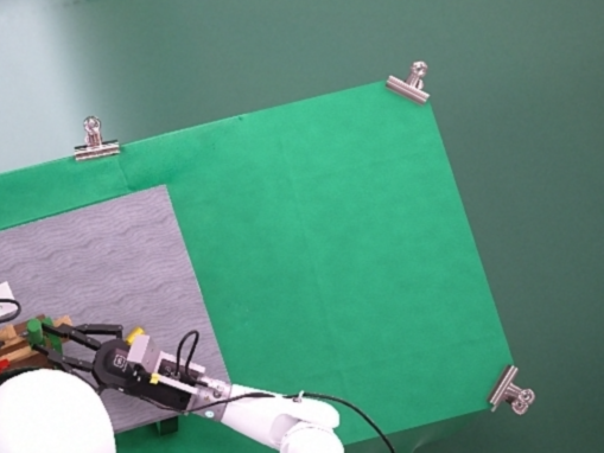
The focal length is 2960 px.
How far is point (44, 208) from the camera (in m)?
4.890
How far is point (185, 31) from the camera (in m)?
5.760
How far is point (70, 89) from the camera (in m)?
5.708
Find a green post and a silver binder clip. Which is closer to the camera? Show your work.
Green post: at (33, 325), depth ≈ 444.5 cm
Silver binder clip: at (91, 136), depth ≈ 493.3 cm
Depths: 444.5 < 493.3
Closer: green post
